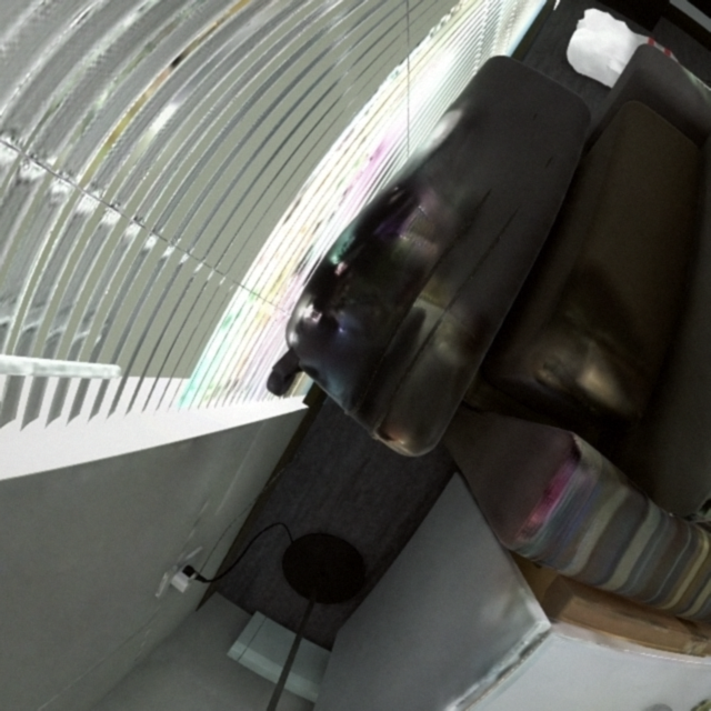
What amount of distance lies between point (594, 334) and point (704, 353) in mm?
130

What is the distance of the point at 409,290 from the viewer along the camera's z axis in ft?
1.541

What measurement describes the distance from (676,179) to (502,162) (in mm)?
278

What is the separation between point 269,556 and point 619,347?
40.70 inches

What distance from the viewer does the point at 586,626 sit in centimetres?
24.2

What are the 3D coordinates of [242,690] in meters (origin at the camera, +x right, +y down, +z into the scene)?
(-0.301, 0.895, 0.615)

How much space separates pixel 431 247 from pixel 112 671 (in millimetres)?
947

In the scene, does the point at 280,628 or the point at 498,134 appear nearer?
the point at 498,134

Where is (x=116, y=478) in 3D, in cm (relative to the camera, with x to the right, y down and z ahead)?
(-19.4, 9.9, 23.1)

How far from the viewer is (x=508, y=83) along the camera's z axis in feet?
1.571

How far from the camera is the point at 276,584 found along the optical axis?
3.048 ft

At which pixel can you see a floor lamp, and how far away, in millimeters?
(319, 577), 859 millimeters

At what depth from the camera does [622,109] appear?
1.172ft

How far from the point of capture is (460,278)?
467mm

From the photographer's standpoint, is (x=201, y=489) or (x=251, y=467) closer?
(x=201, y=489)

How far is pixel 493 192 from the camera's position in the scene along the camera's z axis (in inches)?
18.05

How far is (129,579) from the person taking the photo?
321 millimetres

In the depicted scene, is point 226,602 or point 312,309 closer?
point 312,309
